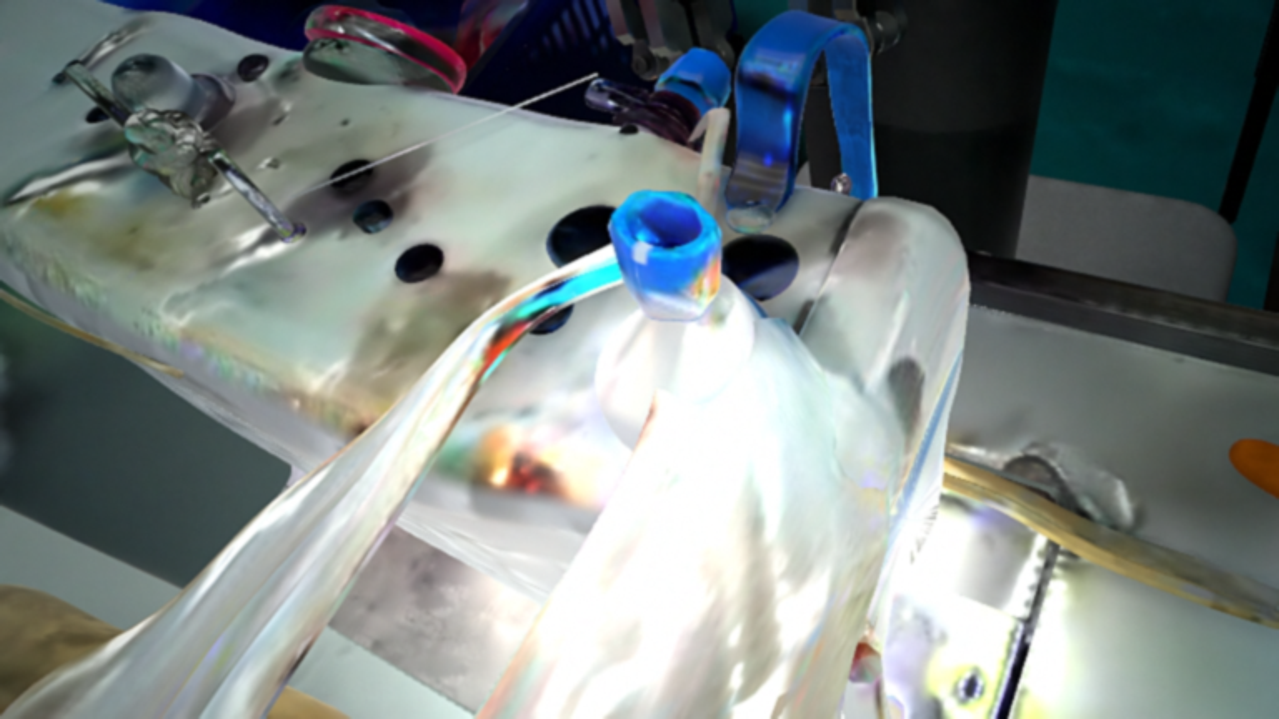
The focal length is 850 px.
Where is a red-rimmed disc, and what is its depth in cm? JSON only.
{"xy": [395, 44], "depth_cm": 21.9}
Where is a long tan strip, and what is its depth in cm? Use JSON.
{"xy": [1148, 565], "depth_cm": 31.9}
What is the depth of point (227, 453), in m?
0.324
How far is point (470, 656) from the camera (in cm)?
37.1
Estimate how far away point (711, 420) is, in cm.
13.2
